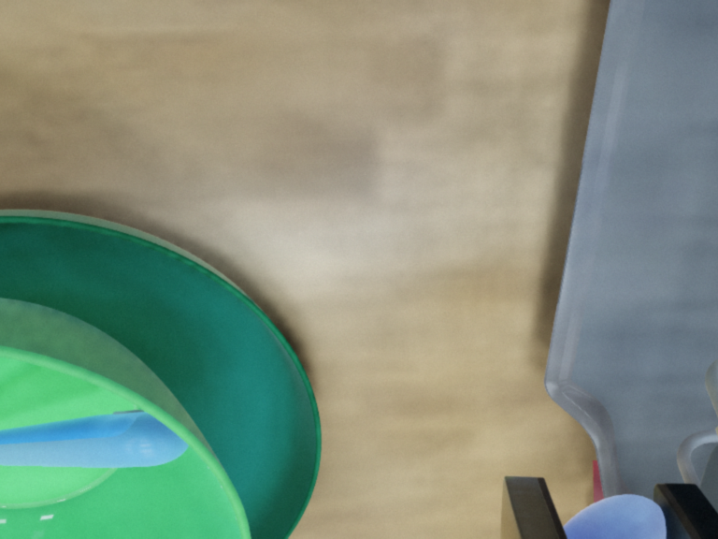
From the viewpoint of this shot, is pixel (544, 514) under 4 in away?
no

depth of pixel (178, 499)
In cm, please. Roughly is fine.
approx. 31 cm

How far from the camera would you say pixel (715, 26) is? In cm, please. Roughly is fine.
approx. 26 cm

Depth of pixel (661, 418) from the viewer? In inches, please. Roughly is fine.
approx. 13 in

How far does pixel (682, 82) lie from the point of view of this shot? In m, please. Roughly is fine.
approx. 0.26 m

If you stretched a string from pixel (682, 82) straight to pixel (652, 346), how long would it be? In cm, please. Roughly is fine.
approx. 9 cm

